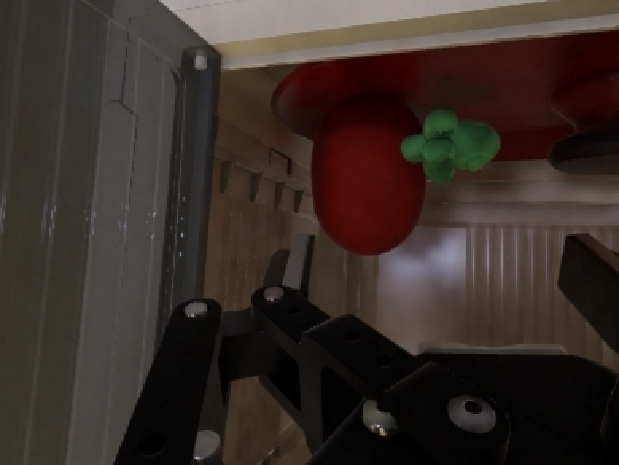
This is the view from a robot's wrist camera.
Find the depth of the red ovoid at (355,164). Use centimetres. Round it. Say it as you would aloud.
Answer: twenty-five centimetres
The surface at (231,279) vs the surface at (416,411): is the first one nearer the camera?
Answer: no
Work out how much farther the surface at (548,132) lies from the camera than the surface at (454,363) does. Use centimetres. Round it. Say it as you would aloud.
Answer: twenty-three centimetres
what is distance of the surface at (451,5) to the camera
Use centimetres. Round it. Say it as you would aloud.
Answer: twelve centimetres
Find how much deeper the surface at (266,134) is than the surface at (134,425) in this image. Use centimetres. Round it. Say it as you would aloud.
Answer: twenty centimetres
